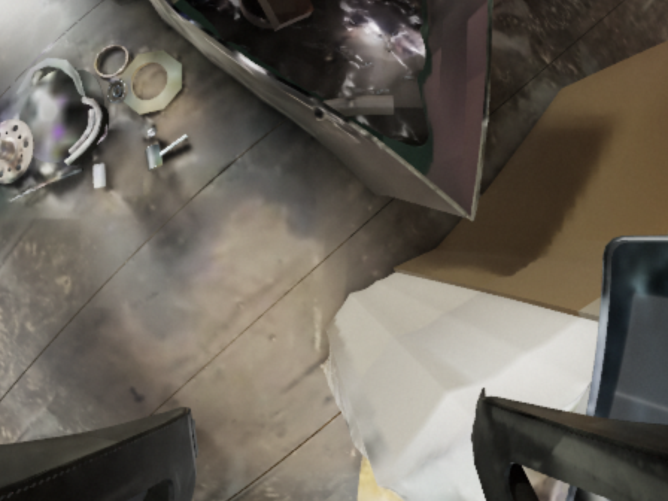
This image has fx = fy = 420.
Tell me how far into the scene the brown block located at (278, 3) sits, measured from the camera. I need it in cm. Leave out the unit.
37.9

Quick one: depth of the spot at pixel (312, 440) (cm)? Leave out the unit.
58.9

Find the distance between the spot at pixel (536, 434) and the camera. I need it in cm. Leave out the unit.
6.0

